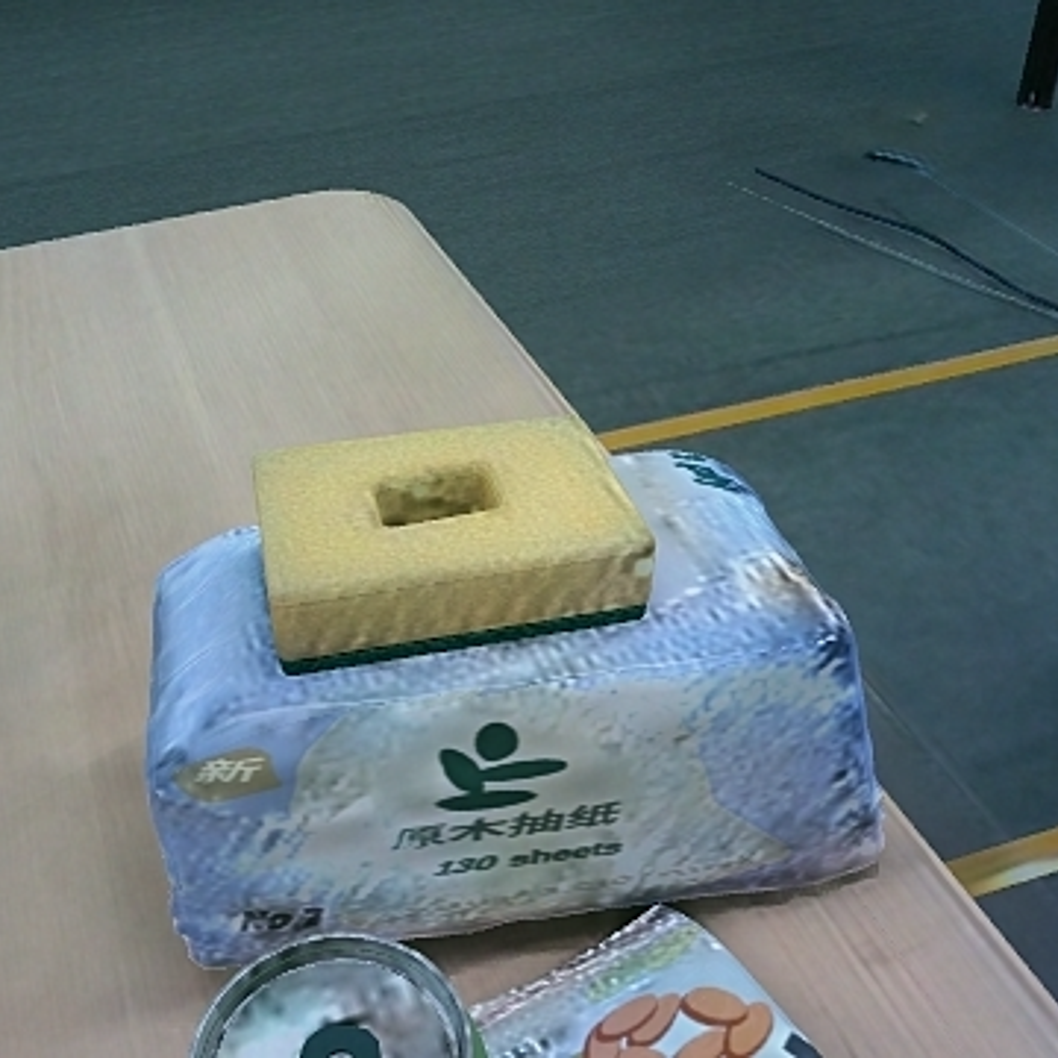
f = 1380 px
Operator: The length of the yellow sponge is what?
Robot: 10.6cm, roughly.
